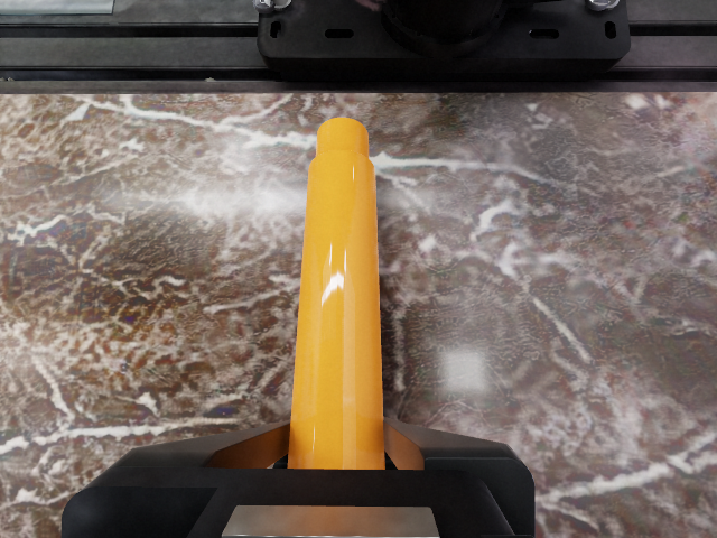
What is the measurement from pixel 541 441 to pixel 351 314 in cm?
11.9

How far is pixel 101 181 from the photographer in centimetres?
18.3

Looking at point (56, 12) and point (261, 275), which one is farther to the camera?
point (56, 12)

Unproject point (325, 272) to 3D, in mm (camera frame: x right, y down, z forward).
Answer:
(-12, 1, 119)

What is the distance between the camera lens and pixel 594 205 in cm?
17.2

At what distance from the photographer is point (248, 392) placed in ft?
0.530

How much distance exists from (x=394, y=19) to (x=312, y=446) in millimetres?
199

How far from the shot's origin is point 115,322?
0.169 m

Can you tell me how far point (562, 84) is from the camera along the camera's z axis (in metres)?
0.185

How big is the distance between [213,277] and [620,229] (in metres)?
0.218

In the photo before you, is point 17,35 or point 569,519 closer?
point 569,519

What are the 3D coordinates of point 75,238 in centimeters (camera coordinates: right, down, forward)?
(-15.7, -1.7, 17.8)

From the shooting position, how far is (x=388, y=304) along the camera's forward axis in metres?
0.167

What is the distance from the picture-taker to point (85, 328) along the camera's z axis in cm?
16.9

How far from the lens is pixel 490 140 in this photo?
18.0 centimetres

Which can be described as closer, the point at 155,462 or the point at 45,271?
the point at 155,462

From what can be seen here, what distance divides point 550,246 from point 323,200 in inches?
4.87
